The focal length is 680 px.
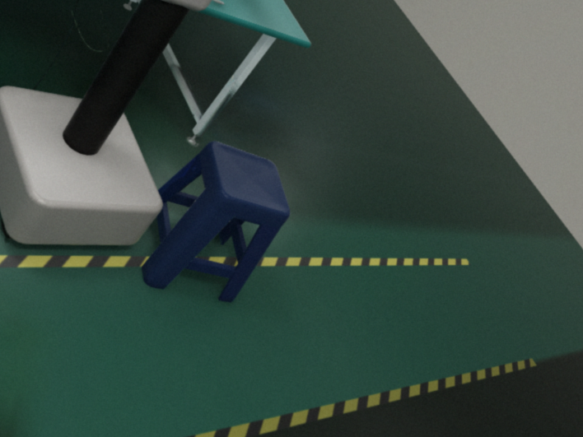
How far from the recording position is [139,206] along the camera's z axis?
89.03 inches

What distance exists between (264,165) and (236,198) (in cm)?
29.4

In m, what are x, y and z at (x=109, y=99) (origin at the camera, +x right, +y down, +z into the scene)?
(-0.564, -0.368, 2.117)

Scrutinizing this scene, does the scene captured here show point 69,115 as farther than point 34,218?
Yes

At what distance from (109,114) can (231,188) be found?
0.46 m

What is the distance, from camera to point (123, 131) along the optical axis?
2.46 meters

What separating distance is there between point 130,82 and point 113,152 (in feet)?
1.16

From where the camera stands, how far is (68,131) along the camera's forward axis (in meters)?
2.23

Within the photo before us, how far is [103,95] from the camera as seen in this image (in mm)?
2110

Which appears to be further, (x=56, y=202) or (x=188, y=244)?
(x=188, y=244)

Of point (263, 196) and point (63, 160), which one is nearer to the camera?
point (63, 160)

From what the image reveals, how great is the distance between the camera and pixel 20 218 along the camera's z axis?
206.8cm

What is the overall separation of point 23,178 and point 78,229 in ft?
0.79

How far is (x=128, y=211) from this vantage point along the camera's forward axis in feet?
7.33

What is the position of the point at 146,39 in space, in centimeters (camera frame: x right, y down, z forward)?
(-42.2, -52.1, 198.5)

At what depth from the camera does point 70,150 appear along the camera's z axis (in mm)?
2232

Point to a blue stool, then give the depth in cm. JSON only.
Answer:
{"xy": [222, 209], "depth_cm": 227.3}

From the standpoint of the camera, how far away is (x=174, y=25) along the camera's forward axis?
1980mm
